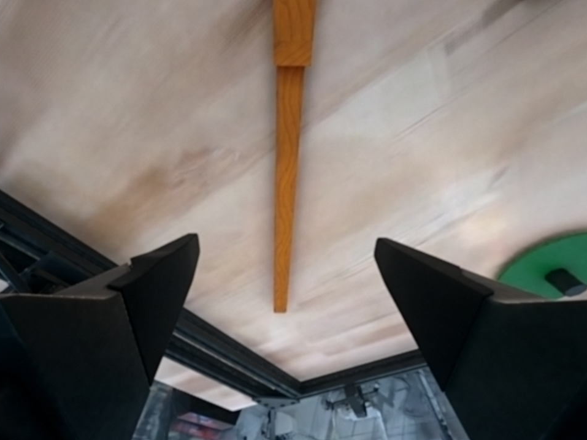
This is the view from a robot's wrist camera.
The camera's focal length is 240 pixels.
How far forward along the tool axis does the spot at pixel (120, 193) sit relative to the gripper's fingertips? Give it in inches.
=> That'd be 3.2 inches.
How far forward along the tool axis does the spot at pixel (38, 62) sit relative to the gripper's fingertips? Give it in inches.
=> That'd be 2.5 inches.
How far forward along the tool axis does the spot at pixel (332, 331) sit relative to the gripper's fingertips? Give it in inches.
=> That'd be 5.0 inches.
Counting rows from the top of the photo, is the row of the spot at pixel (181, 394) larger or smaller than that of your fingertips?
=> The row number is larger for the spot at pixel (181, 394).
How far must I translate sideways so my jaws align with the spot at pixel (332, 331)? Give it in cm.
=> About 6.8 centimetres right.
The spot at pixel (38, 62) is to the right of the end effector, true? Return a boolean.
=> False
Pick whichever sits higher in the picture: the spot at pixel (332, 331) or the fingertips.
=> The fingertips are higher in the picture.
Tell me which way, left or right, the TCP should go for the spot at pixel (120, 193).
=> Left, as far as I can tell.
